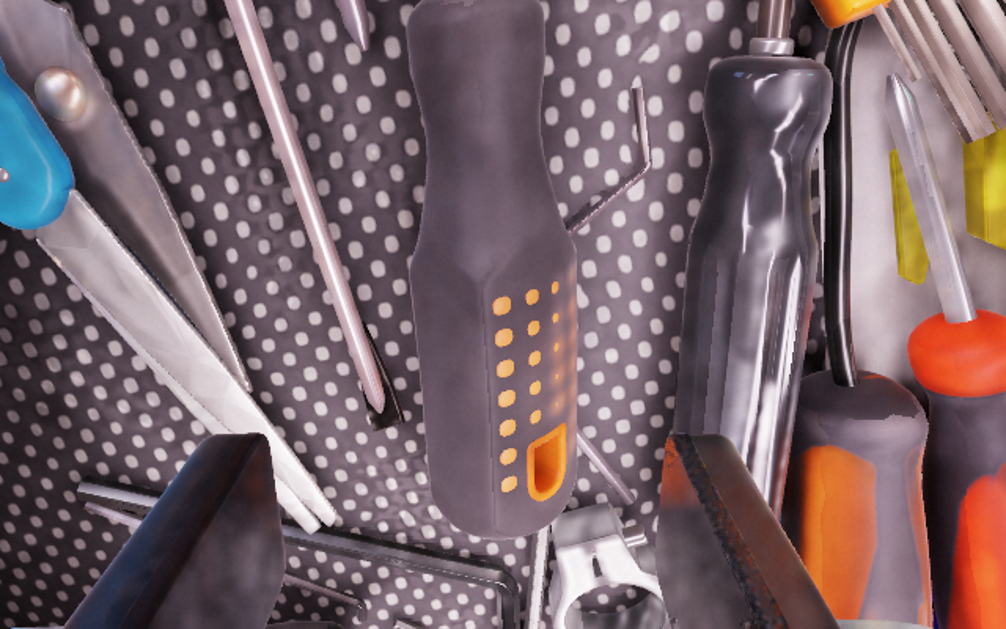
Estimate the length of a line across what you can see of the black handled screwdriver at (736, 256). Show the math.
True size ≈ 2.3 cm
Endpoints: (687, 252), (817, 263)
Size in the image = √((817 − 687)² + (263 − 252)²) = 130 px
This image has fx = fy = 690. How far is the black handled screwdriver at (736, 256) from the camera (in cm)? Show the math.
Distance from the camera = focal length × true size ÷ size in the image = 690 × 2.3 ÷ 130 = 12.2 cm
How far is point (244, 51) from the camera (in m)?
0.12
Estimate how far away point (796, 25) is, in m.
0.13
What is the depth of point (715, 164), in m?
0.12
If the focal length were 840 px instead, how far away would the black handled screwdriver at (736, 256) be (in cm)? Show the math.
Distance from the camera = focal length × true size ÷ size in the image = 840 × 2.3 ÷ 130 = 14.9 cm
